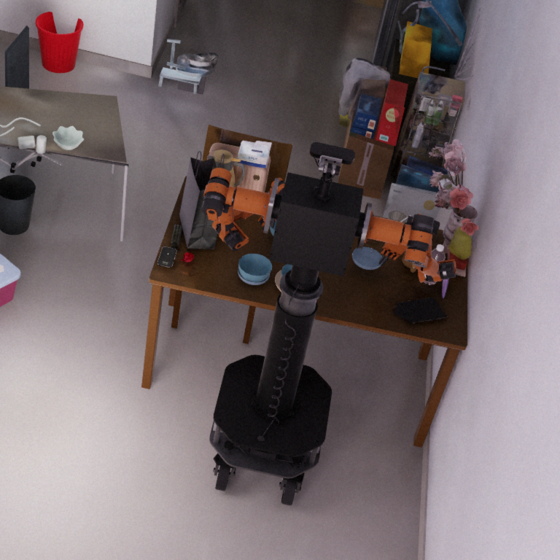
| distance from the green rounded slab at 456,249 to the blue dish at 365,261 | 41 cm |
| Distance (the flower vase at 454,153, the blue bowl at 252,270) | 99 cm |
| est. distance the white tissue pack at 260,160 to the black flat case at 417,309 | 95 cm |
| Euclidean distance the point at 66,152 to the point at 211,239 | 117 cm |
